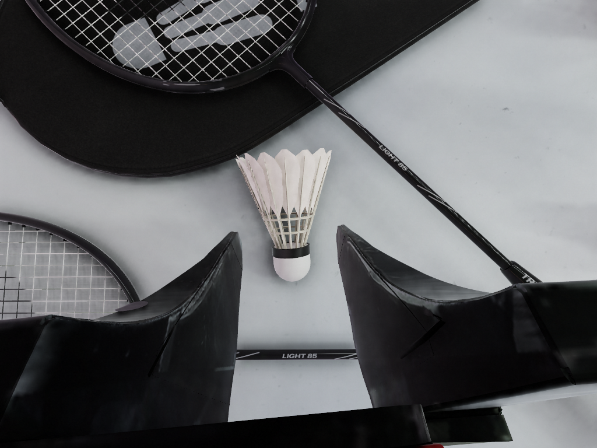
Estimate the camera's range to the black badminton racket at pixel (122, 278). About 218 mm.
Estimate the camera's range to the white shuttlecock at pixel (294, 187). About 190 mm.
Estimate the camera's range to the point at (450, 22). About 254 mm.
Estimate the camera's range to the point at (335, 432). About 27 mm.
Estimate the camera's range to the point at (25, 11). About 228 mm.
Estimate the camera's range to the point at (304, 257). About 210 mm.
